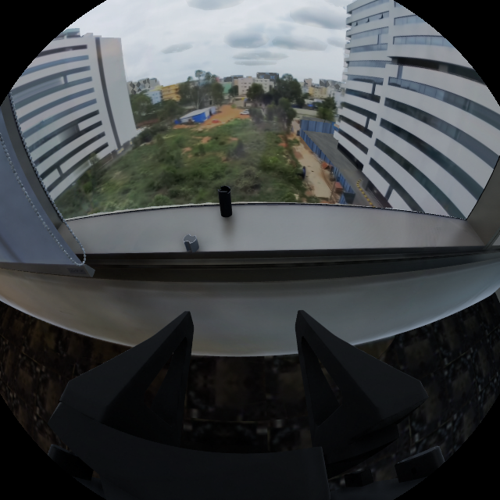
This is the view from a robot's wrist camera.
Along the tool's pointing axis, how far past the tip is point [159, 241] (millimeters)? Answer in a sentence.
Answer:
The forward offset of point [159, 241] from the gripper's fingertips along the gripper's axis is 249 millimeters.
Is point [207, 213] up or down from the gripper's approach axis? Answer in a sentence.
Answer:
For pointing at point [207, 213], the required vertical shift in gripper coordinates is down.
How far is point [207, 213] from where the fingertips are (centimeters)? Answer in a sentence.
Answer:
The distance from the fingertips to point [207, 213] is 33 centimeters.
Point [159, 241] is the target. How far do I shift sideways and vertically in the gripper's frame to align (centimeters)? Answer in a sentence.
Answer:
To line the gripper up with point [159, 241] in its own frame, it should move 16 centimeters to the left and 5 centimeters down.
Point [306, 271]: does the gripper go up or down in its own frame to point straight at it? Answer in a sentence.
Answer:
In the gripper frame, the vertical direction toward point [306, 271] is down.
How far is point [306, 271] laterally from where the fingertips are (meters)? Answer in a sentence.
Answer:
The horizontal offset in the image from the tool tip to point [306, 271] is 0.12 meters to the right.
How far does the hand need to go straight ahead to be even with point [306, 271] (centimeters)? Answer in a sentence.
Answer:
For the fingertips to be even with point [306, 271], the arm must advance 25 centimeters.
